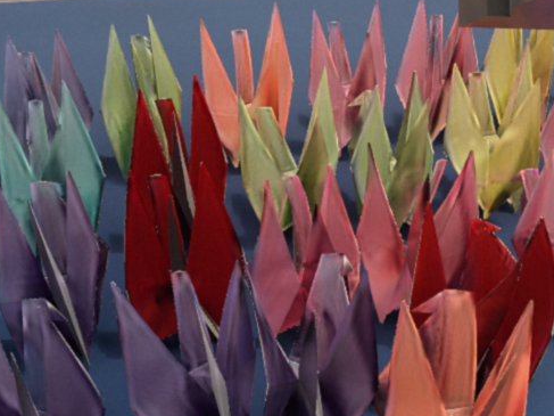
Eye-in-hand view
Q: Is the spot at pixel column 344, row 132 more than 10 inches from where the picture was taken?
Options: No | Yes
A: Yes
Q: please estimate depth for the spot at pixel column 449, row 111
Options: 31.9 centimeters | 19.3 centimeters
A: 31.9 centimeters
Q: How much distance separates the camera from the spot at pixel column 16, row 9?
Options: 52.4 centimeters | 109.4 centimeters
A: 52.4 centimeters
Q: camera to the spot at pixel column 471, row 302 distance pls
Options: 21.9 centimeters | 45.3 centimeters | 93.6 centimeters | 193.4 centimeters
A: 21.9 centimeters
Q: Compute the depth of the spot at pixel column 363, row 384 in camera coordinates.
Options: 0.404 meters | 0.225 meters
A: 0.225 meters
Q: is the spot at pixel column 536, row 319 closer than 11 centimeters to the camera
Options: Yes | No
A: No
